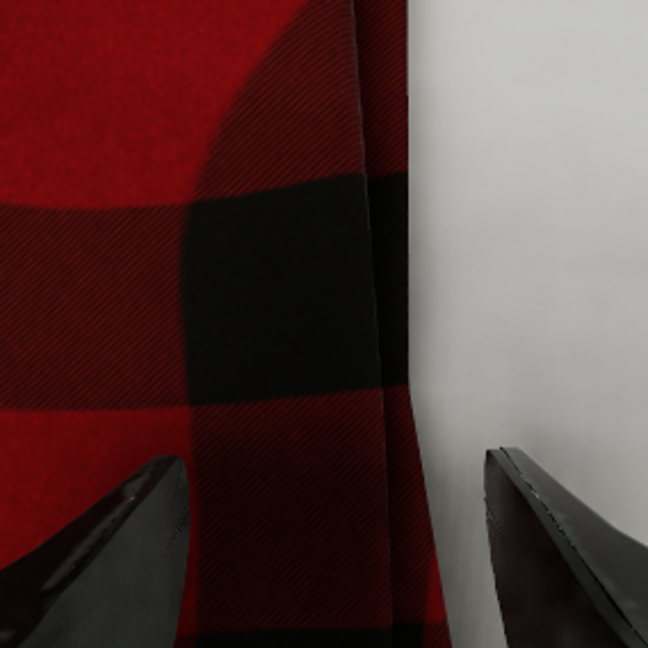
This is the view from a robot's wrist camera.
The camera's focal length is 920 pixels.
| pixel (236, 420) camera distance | 16.1 cm |
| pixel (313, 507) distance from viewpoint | 16.2 cm |
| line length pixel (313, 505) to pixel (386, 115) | 7.2 cm |
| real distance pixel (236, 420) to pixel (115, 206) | 4.3 cm |
